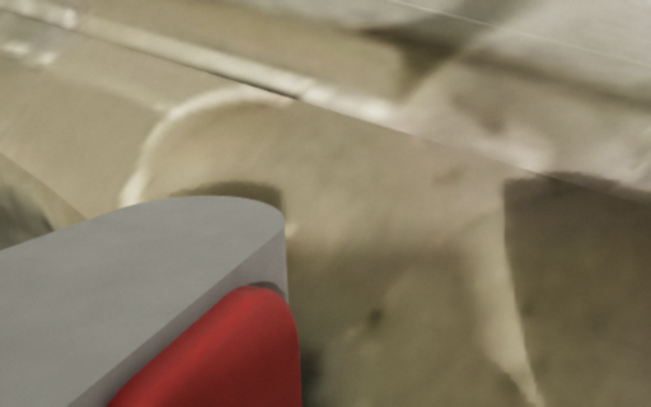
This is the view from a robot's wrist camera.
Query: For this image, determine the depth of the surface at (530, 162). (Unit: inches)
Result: 5.1 in.
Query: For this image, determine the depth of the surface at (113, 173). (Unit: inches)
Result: 5.1 in.
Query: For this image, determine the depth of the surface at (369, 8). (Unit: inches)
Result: 5.3 in.
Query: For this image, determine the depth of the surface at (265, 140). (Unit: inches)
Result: 5.3 in.
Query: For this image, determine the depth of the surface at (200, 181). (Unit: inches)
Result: 5.1 in.
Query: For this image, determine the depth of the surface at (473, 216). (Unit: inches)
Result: 4.9 in.
